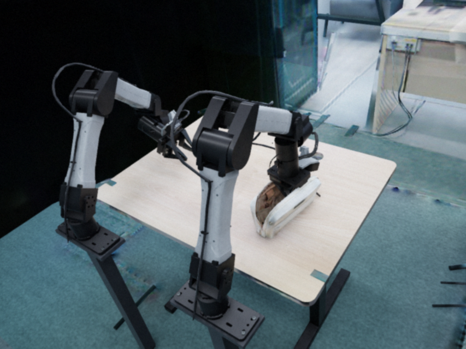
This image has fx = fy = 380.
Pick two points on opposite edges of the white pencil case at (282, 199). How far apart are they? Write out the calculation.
Physical size: about 12.5 cm
Opposite edges: (267, 183), (296, 215)
Size in pixels = sqrt((296 - 267)^2 + (215 - 183)^2) = 43 px
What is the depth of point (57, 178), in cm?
215.7
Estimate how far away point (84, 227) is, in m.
1.013
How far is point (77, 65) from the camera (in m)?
1.953
